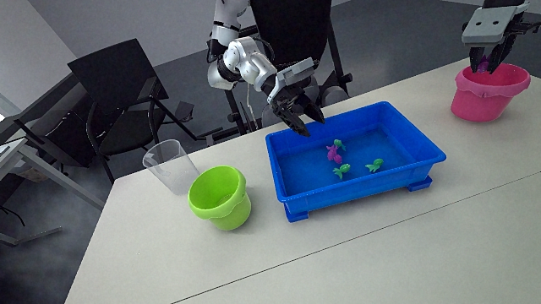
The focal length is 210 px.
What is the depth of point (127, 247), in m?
0.48
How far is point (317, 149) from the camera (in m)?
0.54
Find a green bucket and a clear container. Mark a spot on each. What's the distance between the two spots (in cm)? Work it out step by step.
Green bucket: at (220, 183), depth ≈ 48.1 cm
Clear container: at (182, 167), depth ≈ 50.6 cm
Difference across the image ≈ 10.3 cm
Depth difference = 50.6 - 48.1 = 2.5 cm
Total distance = sqrt(difference across the image^2 + depth difference^2) = sqrt(10.3^2 + 2.5^2) = 10.6 cm
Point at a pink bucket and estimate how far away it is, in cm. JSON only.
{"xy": [483, 105], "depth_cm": 46.0}
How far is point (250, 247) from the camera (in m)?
0.41
